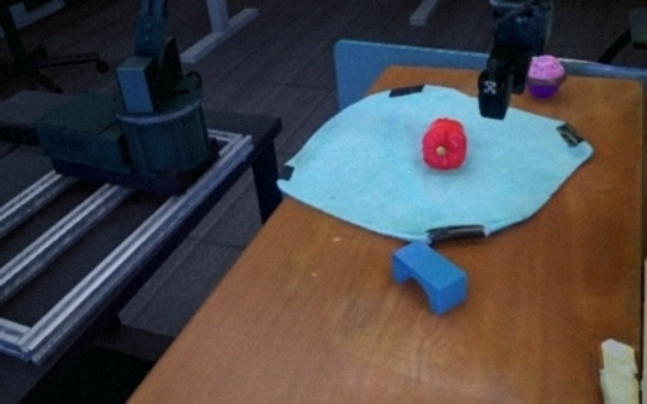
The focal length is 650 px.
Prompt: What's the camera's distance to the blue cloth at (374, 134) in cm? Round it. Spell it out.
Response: seventy-seven centimetres

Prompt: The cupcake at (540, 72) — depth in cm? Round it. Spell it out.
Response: seventy-nine centimetres

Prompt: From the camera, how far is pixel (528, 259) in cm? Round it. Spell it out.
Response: fifty-seven centimetres

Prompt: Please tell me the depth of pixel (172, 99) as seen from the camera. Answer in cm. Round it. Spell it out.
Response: sixty-eight centimetres

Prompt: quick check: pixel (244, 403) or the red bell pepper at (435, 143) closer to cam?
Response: pixel (244, 403)

